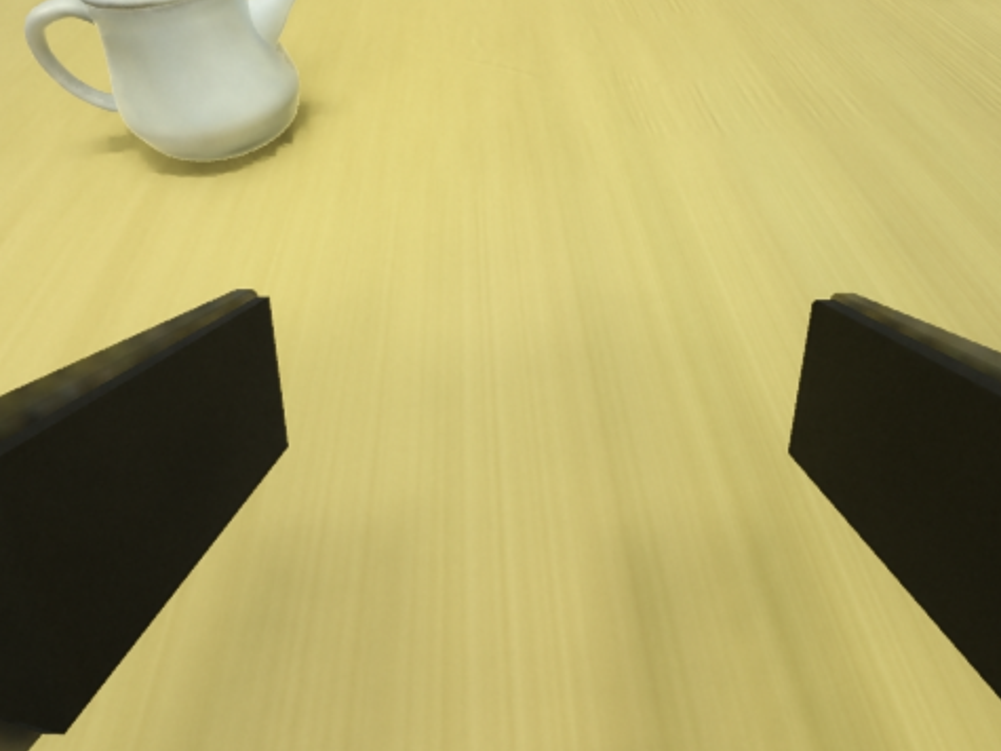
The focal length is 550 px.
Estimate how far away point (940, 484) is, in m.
0.060
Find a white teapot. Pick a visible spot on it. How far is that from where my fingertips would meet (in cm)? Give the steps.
Where the fingertips would meet: pixel (538, 378), depth ≈ 9.3 cm
White teapot: pixel (197, 47), depth ≈ 23.0 cm
Forward = object depth − fingertip depth = 23.0 − 9.3 = 13.7 cm
Right of the fingertips ≈ -13.5 cm
Down from the fingertips ≈ -12.1 cm
Distance = √(forward² + right² + down²) = √(13.7² + (-13.5)² + (-12.1)²) = 22.7 cm
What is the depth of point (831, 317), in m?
0.082
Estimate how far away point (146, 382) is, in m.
0.061
